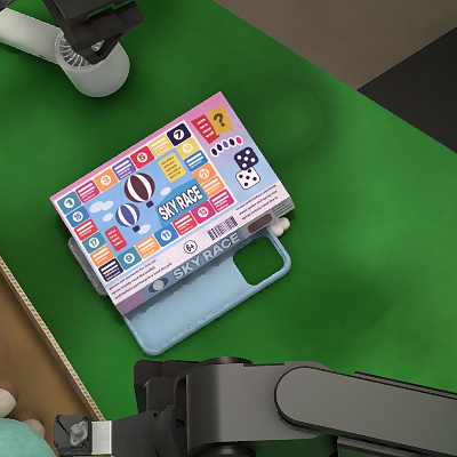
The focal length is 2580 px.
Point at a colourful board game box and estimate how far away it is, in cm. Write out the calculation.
Pixel: (137, 238)
Endpoints: (85, 256), (259, 148)
Size in the image = sqrt((259 - 85)**2 + (256 - 148)**2) = 205 px
True size ~ 17.7 cm
Distance from the camera = focal length * true size / size in the image = 2580 * 17.7 / 205 = 222.8 cm
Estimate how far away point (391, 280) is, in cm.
222.3
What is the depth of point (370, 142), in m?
2.271
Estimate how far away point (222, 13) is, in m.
2.345
